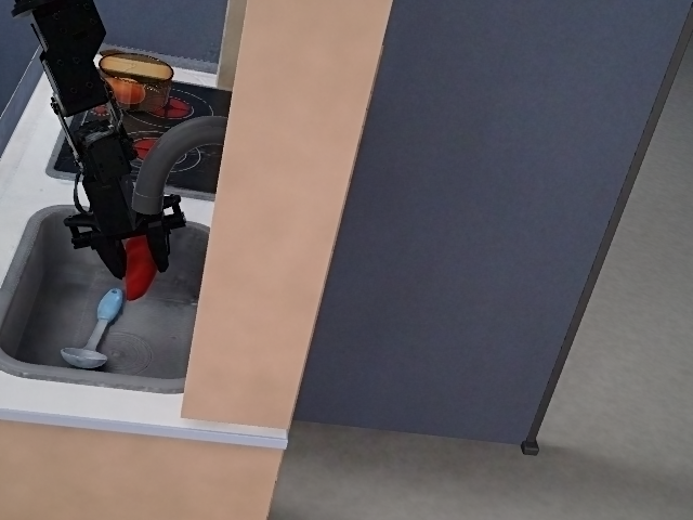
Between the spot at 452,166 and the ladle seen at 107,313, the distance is 759 mm.
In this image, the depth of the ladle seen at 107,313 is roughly 873 mm.
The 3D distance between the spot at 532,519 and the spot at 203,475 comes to 1054 mm.
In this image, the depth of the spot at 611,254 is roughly 2530 mm.
